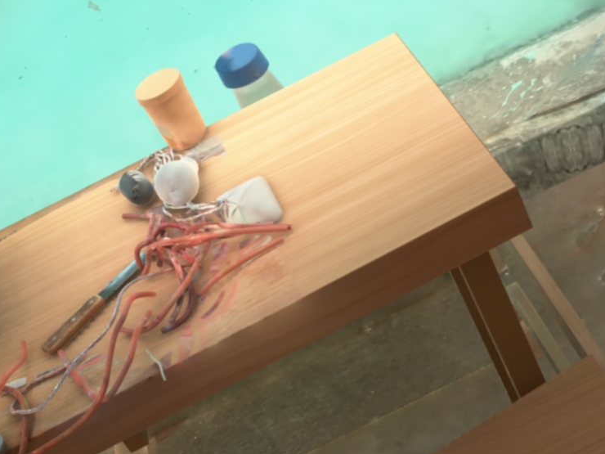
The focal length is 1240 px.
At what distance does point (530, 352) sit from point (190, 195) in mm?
498

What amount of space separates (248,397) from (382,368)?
0.284 metres

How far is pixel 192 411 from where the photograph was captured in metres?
2.478

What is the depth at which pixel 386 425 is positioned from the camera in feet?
7.338

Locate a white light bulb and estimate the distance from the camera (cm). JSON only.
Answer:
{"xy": [173, 190], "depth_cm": 162.4}

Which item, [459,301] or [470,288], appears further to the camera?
[459,301]

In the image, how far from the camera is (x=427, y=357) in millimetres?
2323

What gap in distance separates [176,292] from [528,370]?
0.509 meters

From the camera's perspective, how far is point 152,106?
5.650 feet

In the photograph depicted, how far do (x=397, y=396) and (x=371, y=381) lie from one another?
0.246ft

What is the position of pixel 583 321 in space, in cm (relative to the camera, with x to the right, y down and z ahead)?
(50.8, 17.0, 222.9)

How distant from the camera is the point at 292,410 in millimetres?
2366

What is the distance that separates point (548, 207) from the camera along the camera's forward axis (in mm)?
2497

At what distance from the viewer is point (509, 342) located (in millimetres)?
1627

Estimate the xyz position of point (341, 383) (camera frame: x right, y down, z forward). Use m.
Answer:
(0.074, 0.299, 2.365)

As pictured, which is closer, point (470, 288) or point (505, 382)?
point (470, 288)

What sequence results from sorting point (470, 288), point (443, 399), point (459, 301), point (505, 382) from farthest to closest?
1. point (459, 301)
2. point (443, 399)
3. point (505, 382)
4. point (470, 288)

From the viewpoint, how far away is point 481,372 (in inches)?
88.12
